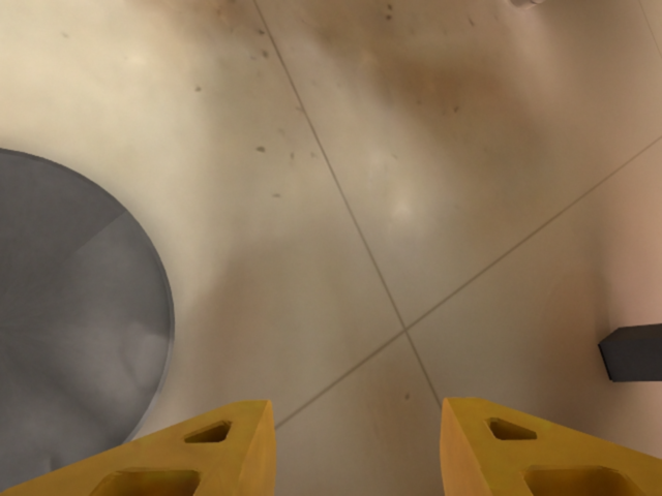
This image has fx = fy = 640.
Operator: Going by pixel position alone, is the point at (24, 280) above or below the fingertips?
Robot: above
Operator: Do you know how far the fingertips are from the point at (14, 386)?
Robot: 283 mm
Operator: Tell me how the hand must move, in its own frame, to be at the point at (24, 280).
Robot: left 164 mm, down 118 mm, forward 208 mm
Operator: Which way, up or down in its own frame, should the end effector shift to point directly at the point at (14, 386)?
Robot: down
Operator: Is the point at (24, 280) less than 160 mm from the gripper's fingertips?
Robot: no
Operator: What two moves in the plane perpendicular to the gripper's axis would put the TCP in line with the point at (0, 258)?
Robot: left 174 mm, down 106 mm
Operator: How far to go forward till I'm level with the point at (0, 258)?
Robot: 209 mm
